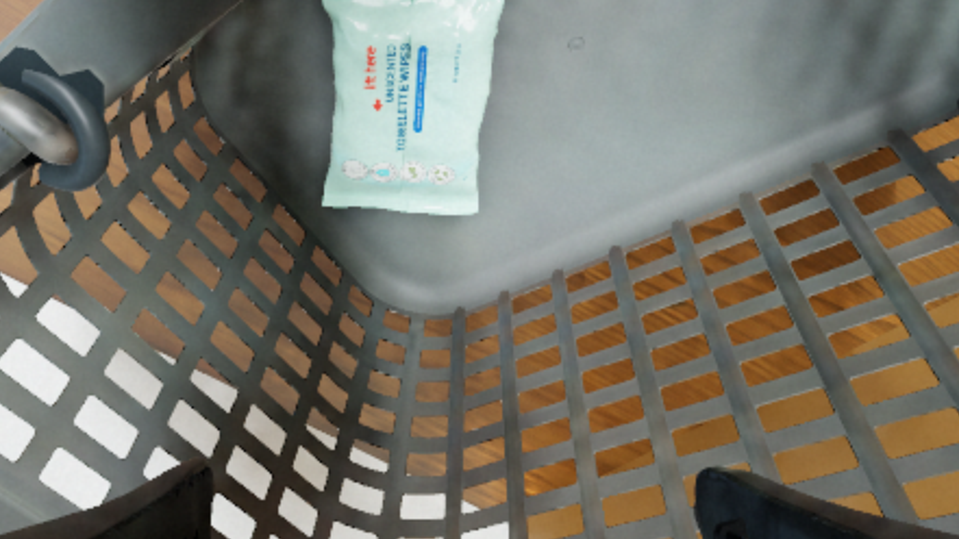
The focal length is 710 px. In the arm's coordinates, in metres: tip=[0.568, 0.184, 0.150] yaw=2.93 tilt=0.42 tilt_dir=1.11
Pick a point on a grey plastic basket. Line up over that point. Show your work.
Grey plastic basket: pixel (649, 20)
Going straight down, the gripper lands at: (475, 33)
Offset right in the image ≈ 0.083 m
Offset up in the image ≈ 0.000 m
Image right, in the arm's axes = (cos(yaw), sin(yaw)) = (cos(2.93), sin(2.93)) = (-0.978, 0.210)
Image up, in the arm's axes = (-sin(yaw), cos(yaw)) = (-0.210, -0.978)
Move = offset right × image right + offset up × image up = 0.083 × (-0.978, 0.210) + 0.000 × (-0.210, -0.978) = (-0.081, 0.017) m
Target = tip + move = (0.568, 0.184) + (-0.081, 0.017) = (0.487, 0.201) m
Distance to move = √((-0.081)² + 0.017²) = 0.083 m
Lined up already (within 0.02 m)? 0.083 ≥ 0.02, so no
